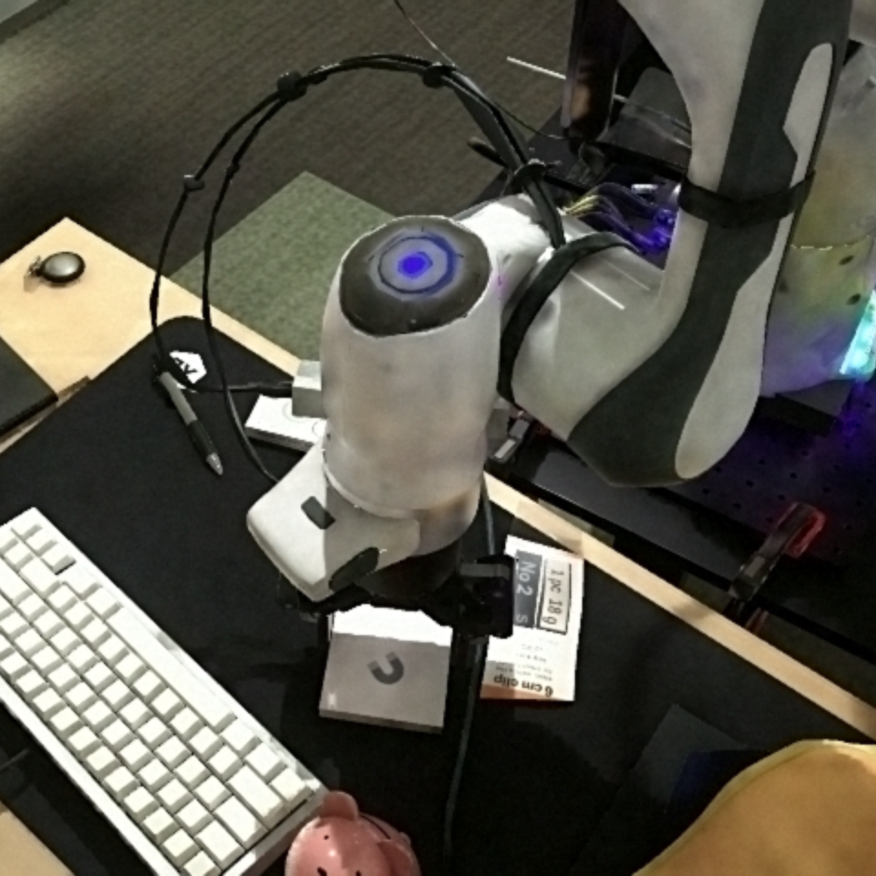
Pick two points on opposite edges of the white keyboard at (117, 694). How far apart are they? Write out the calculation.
Real size ≈ 11.7 cm
Edges: (54, 760), (171, 639)
Size in pixels = √((171 − 54)² + (760 − 639)²) = 168 px
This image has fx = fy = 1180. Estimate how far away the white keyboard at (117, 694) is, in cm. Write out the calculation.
Distance = focal length × real size ÷ size in pixels = 1180 × 11.7 ÷ 168 = 82.2 cm
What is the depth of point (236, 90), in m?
2.546
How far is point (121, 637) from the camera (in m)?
0.823
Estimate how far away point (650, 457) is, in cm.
55.5
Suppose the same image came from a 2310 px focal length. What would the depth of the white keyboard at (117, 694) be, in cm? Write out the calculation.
Distance = focal length × real size ÷ size in pixels = 2310 × 11.7 ÷ 168 = 160.9 cm
